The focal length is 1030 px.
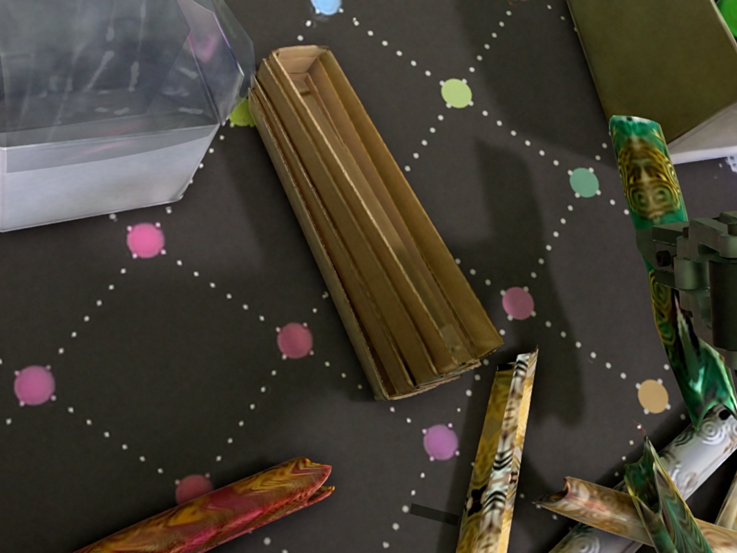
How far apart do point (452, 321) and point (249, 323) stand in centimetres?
7.7

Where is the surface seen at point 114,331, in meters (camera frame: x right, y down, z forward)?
(-0.093, 0.020, 0.375)

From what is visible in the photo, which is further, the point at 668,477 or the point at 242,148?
the point at 242,148

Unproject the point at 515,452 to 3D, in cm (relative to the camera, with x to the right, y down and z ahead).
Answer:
(5.5, 6.6, 39.0)

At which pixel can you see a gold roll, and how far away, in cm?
(496, 492), 38.2 cm

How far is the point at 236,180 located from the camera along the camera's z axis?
16.11 inches

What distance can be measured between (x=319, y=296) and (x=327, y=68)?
90 millimetres

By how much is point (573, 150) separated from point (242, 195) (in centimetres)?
15.3

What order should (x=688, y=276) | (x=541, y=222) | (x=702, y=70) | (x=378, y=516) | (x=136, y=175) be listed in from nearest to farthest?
1. (x=688, y=276)
2. (x=136, y=175)
3. (x=378, y=516)
4. (x=702, y=70)
5. (x=541, y=222)

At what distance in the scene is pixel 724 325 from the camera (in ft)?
0.91

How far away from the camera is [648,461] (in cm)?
37.4

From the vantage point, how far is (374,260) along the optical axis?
0.37m

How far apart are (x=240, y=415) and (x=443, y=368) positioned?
0.257 ft

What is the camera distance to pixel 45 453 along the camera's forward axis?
0.35 m

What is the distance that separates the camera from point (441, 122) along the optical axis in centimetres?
44.6

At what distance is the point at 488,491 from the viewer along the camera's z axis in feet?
1.26

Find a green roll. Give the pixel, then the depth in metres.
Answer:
(675, 533), 0.360 metres

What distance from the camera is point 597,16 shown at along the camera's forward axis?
1.531 feet

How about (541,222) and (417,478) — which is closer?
(417,478)
